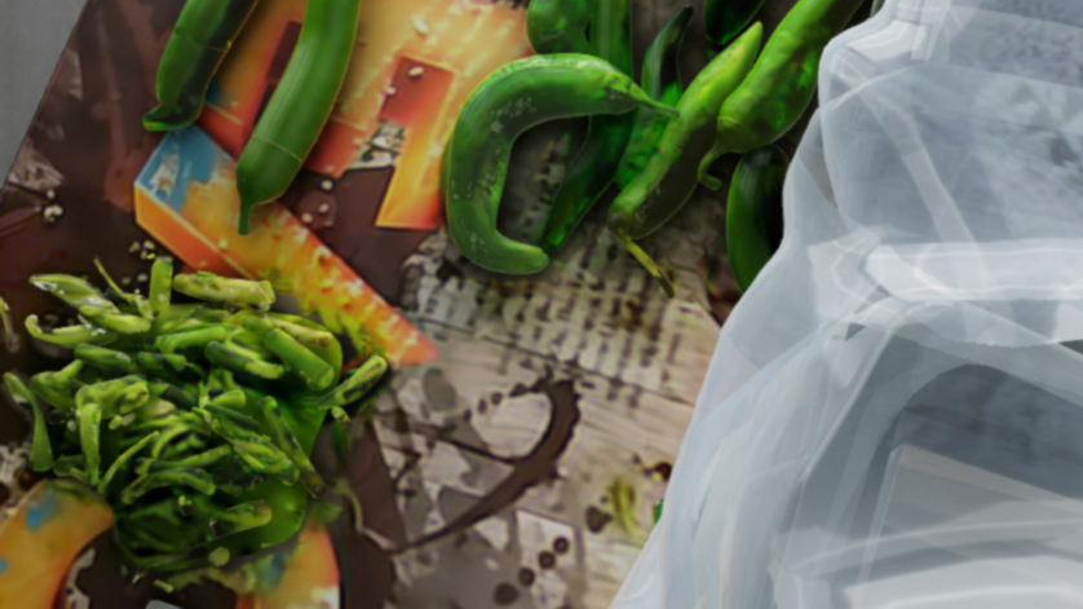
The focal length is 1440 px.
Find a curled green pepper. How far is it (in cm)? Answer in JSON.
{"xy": [544, 85], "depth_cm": 61.1}
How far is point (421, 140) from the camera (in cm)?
63.3
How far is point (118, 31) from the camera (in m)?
0.639
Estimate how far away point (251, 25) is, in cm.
64.2
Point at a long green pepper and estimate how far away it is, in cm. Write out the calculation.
Position in the image: (321, 48)
Opposite edges: (305, 11), (356, 31)
Size in pixels = sqrt((356 - 305)**2 + (31 - 11)**2) = 55 px
True size ~ 2.3 cm
Distance from the camera = focal length * true size / size in pixels = 1440 * 2.3 / 55 = 60.2 cm
